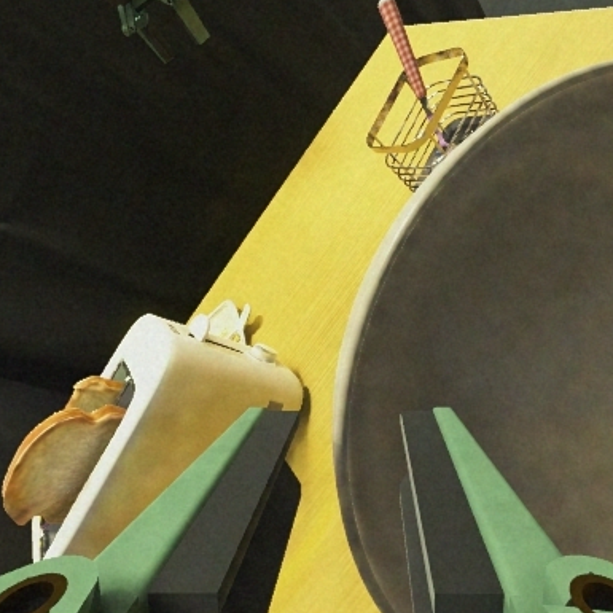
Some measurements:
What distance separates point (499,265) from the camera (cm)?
12.6 centimetres

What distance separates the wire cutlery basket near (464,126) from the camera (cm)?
40.3 centimetres

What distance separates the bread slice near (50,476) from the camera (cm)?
35.1 centimetres

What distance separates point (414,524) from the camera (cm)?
7.3 centimetres

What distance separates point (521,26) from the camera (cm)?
41.3 centimetres

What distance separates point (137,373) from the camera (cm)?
37.2 centimetres

